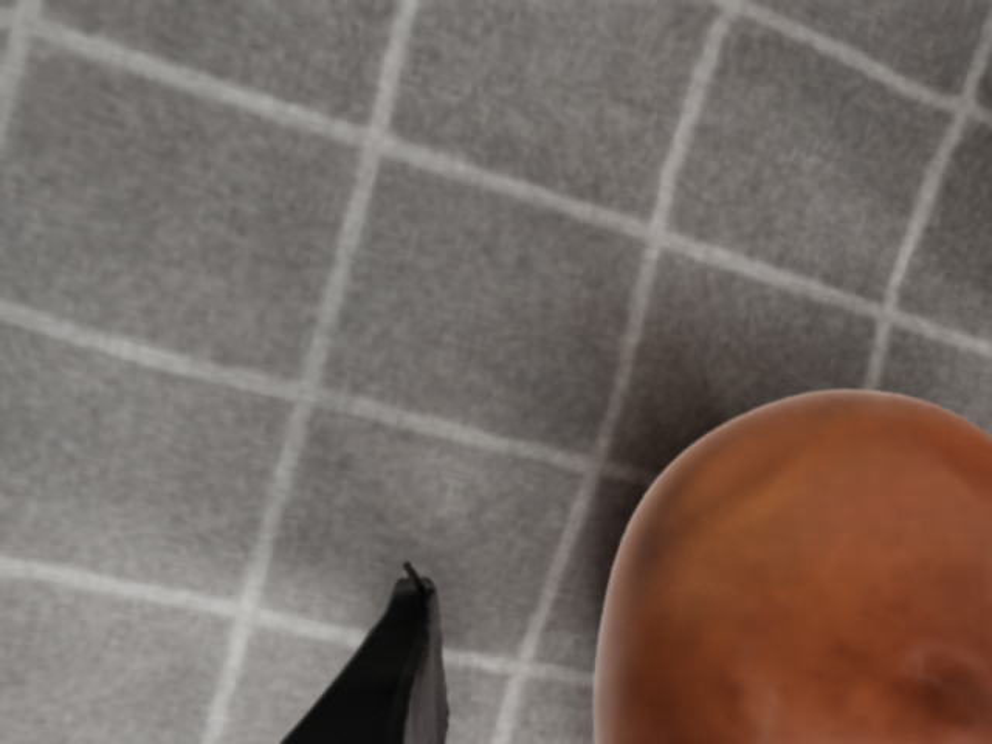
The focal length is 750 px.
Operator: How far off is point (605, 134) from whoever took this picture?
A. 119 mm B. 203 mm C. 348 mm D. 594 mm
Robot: A
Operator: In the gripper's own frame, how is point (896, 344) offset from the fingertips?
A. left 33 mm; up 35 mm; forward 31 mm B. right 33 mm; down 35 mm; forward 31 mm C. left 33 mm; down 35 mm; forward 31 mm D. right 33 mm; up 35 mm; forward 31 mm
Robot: D
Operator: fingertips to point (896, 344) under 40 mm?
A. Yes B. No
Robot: B
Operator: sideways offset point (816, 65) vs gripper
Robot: Right 14 mm
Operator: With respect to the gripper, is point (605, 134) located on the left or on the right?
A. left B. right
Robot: A
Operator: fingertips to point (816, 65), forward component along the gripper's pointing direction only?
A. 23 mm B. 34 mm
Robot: B
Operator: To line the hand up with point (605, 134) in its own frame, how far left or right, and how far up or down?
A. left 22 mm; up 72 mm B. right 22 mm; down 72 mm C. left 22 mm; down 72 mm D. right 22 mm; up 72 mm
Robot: A
